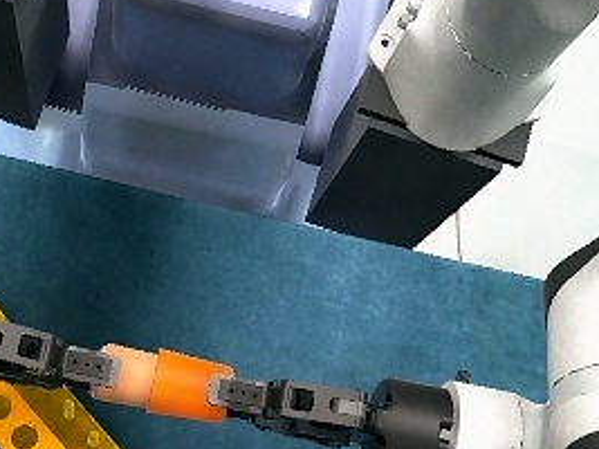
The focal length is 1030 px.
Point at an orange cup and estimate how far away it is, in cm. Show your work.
Pixel: (171, 376)
Edge pixels: (185, 417), (197, 357)
Size in pixels = √((197 − 185)² + (417 − 357)²) = 61 px
Actual size ≈ 4.3 cm
Distance = focal length × actual size / size in pixels = 1030 × 4.3 / 61 = 72.6 cm
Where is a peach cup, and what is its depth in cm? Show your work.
Pixel: (142, 373)
Edge pixels: (120, 403), (132, 350)
Size in pixels = √((132 − 120)² + (403 − 350)²) = 54 px
Actual size ≈ 3.8 cm
Distance = focal length × actual size / size in pixels = 1030 × 3.8 / 54 = 72.5 cm
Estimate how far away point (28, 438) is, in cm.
90.1
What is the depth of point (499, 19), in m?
0.811
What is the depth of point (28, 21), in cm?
107.0
